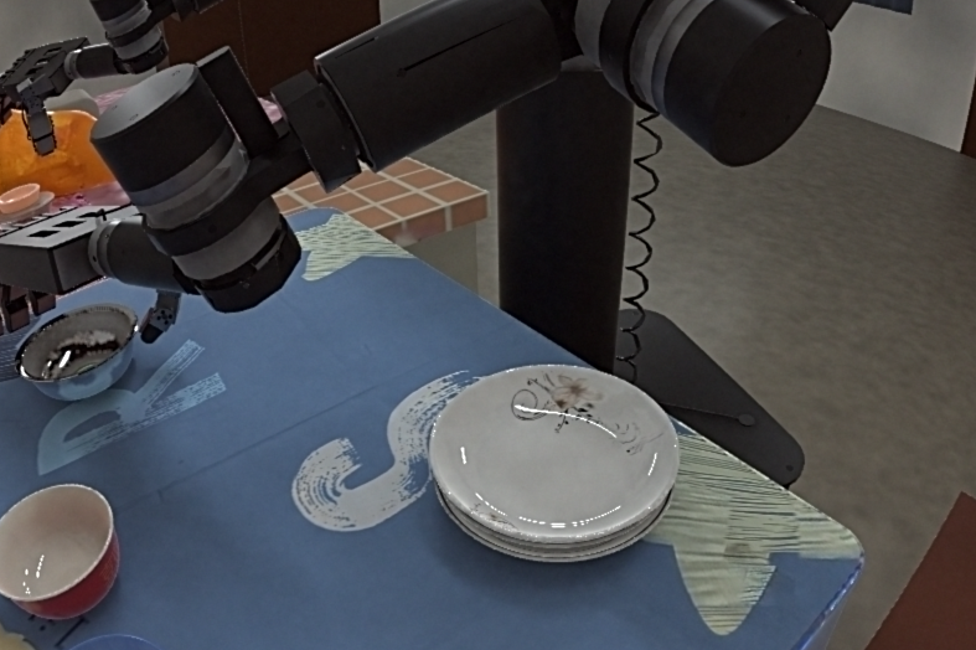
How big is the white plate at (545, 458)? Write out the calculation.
Actual size ≈ 17.2 cm
Opposite edges: (429, 453), (679, 453)
Size in the image = 679 - 429 = 250 px
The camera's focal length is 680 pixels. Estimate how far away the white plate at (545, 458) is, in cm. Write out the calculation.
Depth = focal length · actual size / size in the image = 680 · 17.2 / 250 = 46.8 cm
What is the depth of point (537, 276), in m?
0.834
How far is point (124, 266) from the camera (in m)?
0.414
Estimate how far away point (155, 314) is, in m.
0.571
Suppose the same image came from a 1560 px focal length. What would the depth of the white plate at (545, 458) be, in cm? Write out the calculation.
Depth = focal length · actual size / size in the image = 1560 · 17.2 / 250 = 107.3 cm
